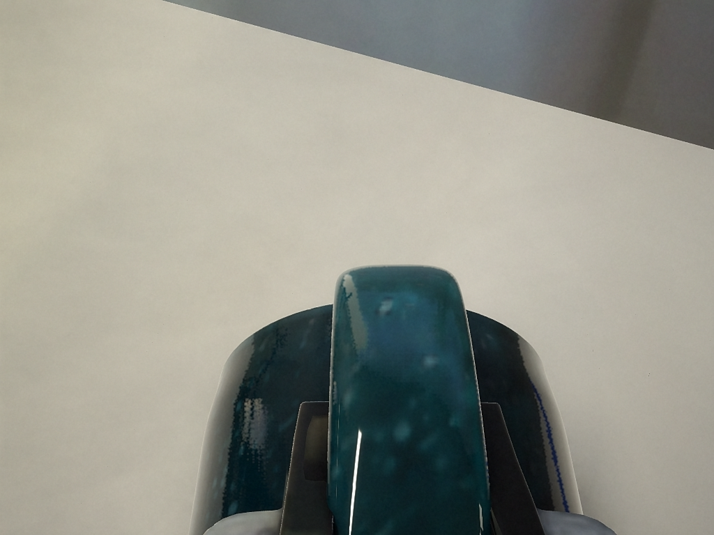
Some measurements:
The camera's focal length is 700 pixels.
[request] Estimate the camera's range to point (256,489). Give it in m. Roughly is fine. Return JSON.
[reply] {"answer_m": 0.14}
[request] Which is farther out, point (431,109) or point (154,440)? Return JSON.
[reply] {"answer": "point (431,109)"}
[request] How far off is point (547,237) from whoever took this picture (m)? Roughly is fine. Return JSON.
[reply] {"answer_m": 0.31}
[request] please estimate depth for point (413,371)
Give it in m. Roughly is fine. Return JSON.
[reply] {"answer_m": 0.11}
[request] So is point (70,346) further from the camera than 0.16 metres, would you say? Return JSON.
[reply] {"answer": true}
